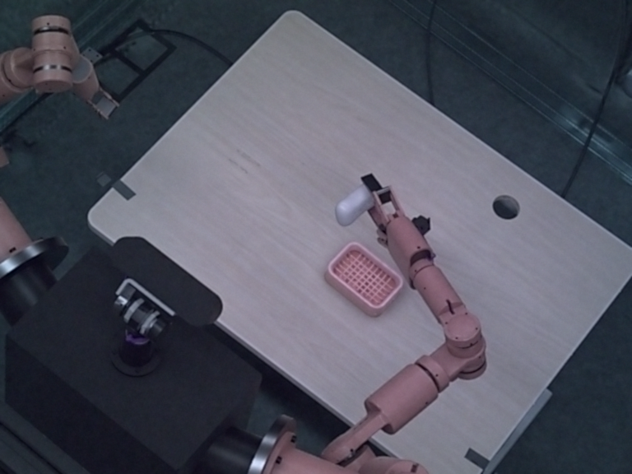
The pink soap dish at pixel (x=359, y=279) appears at a camera distance of 3.17 m.
The distance from the camera to point (x=367, y=48) is 4.18 m.
The distance from the camera to point (x=224, y=10) comes out to 4.17 m.
